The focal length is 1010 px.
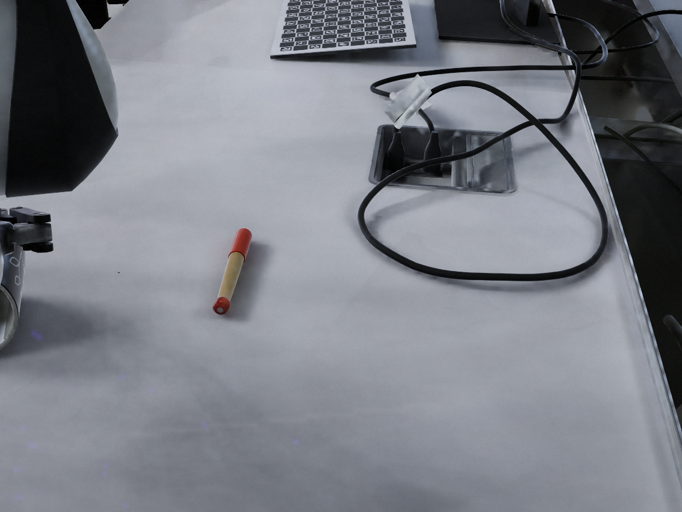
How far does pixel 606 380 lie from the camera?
2.613ft

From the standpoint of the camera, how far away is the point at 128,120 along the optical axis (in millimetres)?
1213

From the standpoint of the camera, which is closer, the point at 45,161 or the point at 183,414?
the point at 45,161

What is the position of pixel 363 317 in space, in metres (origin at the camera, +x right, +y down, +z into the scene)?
(0.019, 0.052, 0.862)

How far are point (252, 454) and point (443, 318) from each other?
9.25 inches

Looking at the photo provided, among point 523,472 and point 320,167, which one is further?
point 320,167

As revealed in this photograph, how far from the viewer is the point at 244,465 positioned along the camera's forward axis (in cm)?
69.5

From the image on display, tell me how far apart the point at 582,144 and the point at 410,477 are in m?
0.636

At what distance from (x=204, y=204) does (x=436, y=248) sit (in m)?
0.243

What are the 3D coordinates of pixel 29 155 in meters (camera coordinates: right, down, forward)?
(-0.143, -0.046, 0.468)

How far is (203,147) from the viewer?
3.784ft

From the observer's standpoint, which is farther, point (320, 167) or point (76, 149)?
point (320, 167)

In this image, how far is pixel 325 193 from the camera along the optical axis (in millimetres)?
1066

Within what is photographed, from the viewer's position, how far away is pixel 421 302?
0.887 meters

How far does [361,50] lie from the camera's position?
1414 mm

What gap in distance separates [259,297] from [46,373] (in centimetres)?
19.4

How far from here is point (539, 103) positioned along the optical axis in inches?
52.01

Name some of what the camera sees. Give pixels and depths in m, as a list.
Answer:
- checkerboard calibration board [359, 15]: 1.546 m
